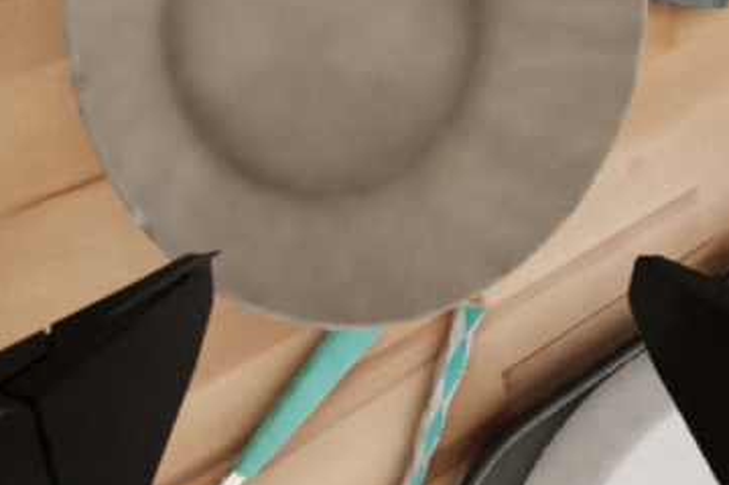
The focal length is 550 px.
lateral delta fingertips to the fork located at (464,329)
Answer in m. Roughly is fine.
Answer:
Should be 0.04 m right.
How far across, left or right, is the surface at (228,163) from the jaws? Answer in m. Roughly is fine.
Answer:
It comes to 0.06 m left.
To center the surface at (595,72) on the gripper's axis, what sideways and vertical motion is required? Answer in m. Roughly is fine.
Answer:
0.07 m right and 0.03 m up.
Q: how far are the fingertips from the surface at (691,120)? Answer in m. Roughly is fine.
Answer:
Estimated at 0.26 m.
